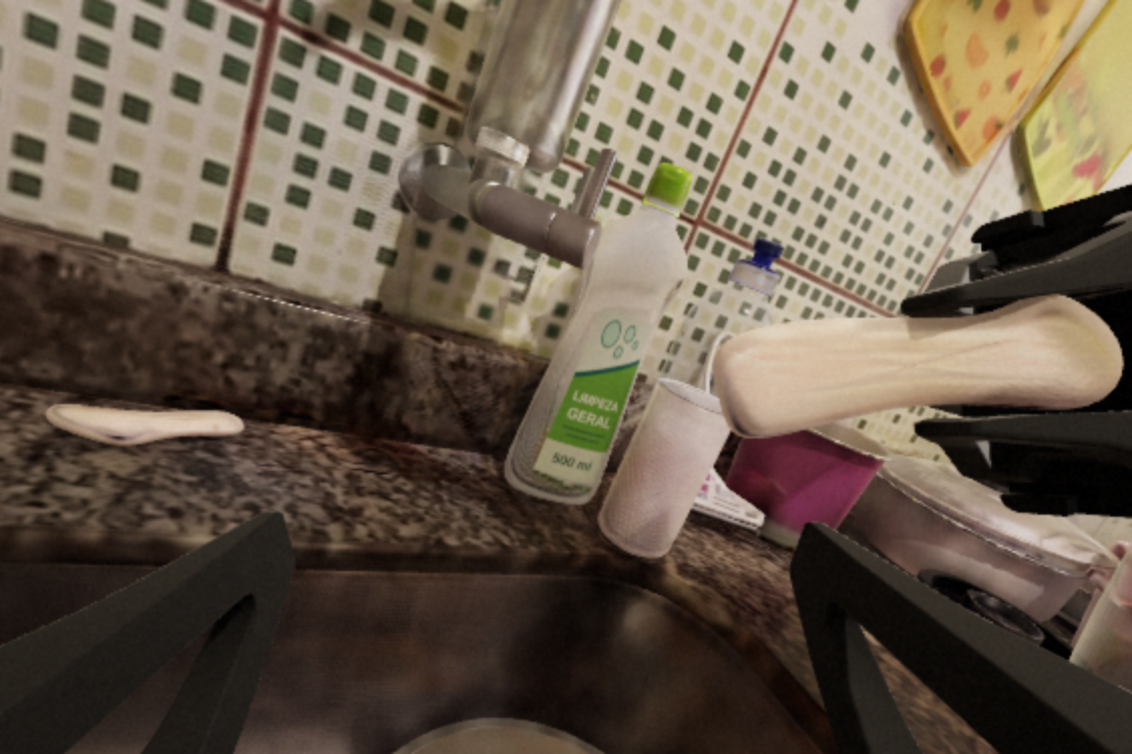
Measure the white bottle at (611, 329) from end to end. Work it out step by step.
Actual span ≈ 21.1 cm
Edge pixels: (540, 498), (662, 211)
Apparent span = √((662 − 540)² + (498 − 211)²) = 312 px
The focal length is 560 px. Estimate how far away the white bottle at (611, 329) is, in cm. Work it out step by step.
Distance from the camera = focal length × actual span ÷ apparent span = 560 × 21.1 ÷ 312 = 37.9 cm
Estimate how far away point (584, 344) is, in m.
0.373
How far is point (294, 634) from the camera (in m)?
0.292
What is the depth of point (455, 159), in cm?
35.5
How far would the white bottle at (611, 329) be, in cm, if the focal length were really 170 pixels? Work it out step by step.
Distance from the camera = focal length × actual span ÷ apparent span = 170 × 21.1 ÷ 312 = 11.5 cm
